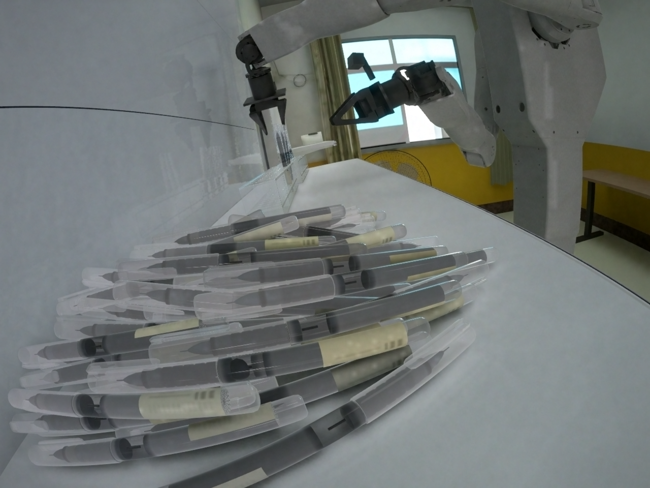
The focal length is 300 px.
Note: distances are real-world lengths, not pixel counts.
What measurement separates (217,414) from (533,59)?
2.922 ft

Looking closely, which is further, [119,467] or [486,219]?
[486,219]

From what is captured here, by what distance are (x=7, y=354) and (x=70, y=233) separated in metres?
0.102

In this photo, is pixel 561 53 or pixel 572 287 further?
pixel 561 53

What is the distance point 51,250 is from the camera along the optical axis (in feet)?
0.470

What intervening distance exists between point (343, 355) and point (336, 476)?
0.042 meters

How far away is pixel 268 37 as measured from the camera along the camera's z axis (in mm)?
500

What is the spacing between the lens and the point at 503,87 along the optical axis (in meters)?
0.652

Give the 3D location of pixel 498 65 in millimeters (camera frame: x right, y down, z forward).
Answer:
(485, -497, 638)

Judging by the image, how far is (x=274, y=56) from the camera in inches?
21.05

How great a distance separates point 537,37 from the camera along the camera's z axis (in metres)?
0.507

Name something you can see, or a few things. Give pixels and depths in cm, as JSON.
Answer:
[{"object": "loose pen", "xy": [375, 394], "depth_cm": 9.1}]

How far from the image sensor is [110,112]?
22.2 cm

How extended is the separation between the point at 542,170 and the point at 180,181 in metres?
0.853

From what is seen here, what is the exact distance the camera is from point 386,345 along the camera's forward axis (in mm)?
104

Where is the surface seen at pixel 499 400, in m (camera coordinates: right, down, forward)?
(0.061, 0.055, 0.083)

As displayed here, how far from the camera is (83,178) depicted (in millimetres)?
183

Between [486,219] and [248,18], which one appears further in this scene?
[248,18]
